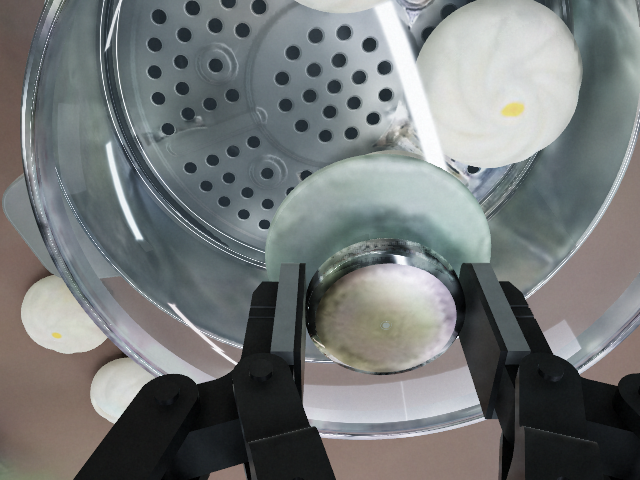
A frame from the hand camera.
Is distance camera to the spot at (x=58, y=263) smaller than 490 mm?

Yes

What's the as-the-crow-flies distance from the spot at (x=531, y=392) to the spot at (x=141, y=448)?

75 mm

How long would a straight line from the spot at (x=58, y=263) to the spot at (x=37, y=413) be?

484 mm

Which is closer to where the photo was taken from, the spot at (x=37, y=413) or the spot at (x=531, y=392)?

The spot at (x=531, y=392)

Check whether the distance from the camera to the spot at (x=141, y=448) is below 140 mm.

Yes

